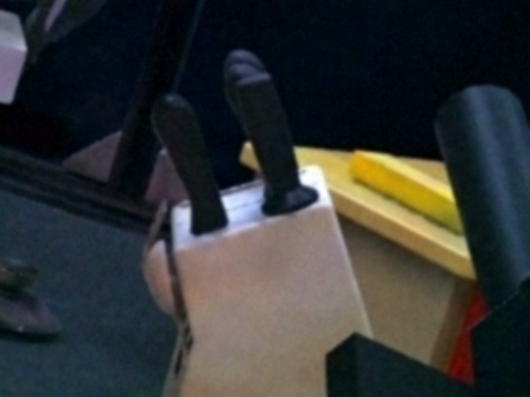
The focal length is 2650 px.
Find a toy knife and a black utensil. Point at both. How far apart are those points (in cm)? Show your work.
Toy knife: pixel (205, 220), depth ≈ 102.9 cm
Black utensil: pixel (259, 88), depth ≈ 101.8 cm
Gap in the image plane ≈ 5.5 cm
Depth gap = 102.9 − 101.8 = 1.1 cm
Straight-line distance = √(gap in the image plane² + depth gap²) = √(5.5² + 1.1²) = 5.6 cm
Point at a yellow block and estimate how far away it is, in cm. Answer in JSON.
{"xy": [432, 190], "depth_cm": 118.2}
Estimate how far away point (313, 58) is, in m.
1.463
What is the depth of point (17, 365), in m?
1.174
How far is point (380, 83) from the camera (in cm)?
145.7
